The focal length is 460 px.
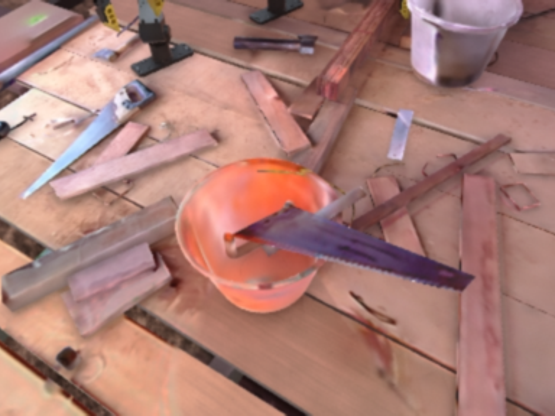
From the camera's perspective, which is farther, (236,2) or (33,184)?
(236,2)

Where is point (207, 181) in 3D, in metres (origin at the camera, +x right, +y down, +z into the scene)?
(-0.135, -0.051, 0.879)

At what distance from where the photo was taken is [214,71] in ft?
4.678

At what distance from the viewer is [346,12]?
1622mm

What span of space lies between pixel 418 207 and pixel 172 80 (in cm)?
82.7

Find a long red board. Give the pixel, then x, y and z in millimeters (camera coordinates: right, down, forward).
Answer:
[482,301], at (386, 176, 888)

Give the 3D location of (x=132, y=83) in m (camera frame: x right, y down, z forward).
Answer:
(-0.434, -0.373, 1.359)

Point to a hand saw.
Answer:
(127, 107)

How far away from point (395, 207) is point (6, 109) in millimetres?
1151

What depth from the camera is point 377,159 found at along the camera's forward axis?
115.8 centimetres

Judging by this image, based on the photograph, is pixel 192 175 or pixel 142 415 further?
pixel 192 175

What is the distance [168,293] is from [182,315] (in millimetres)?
60

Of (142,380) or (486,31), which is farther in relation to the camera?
(486,31)

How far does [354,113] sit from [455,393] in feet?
2.470

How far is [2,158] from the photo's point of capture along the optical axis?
1.208 metres

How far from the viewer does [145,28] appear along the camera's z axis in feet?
4.360

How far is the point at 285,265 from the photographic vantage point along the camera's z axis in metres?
0.966

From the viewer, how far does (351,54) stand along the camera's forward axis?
125.7 centimetres

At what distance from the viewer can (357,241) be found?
0.743 meters
